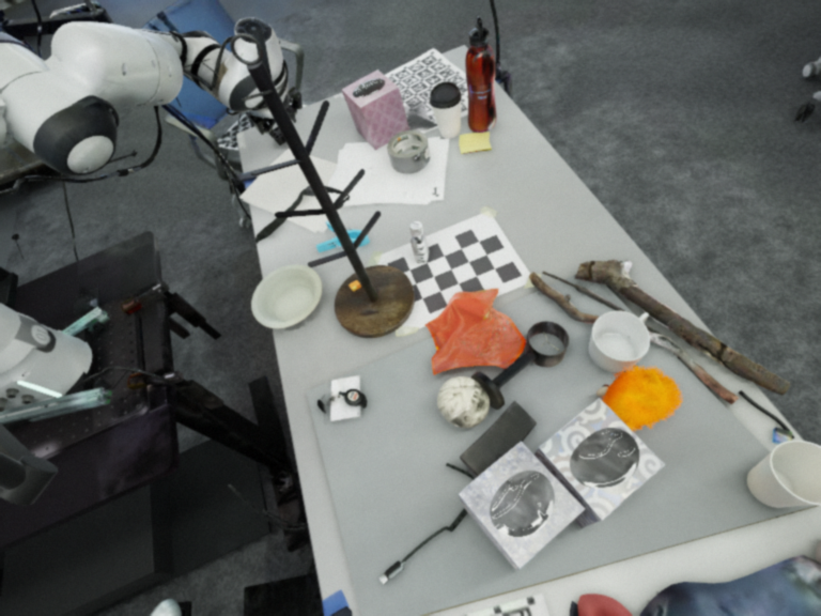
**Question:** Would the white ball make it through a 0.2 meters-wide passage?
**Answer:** yes

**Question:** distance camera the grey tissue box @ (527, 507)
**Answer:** It's 0.571 meters away.

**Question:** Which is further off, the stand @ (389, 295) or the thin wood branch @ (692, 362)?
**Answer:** The stand is further away.

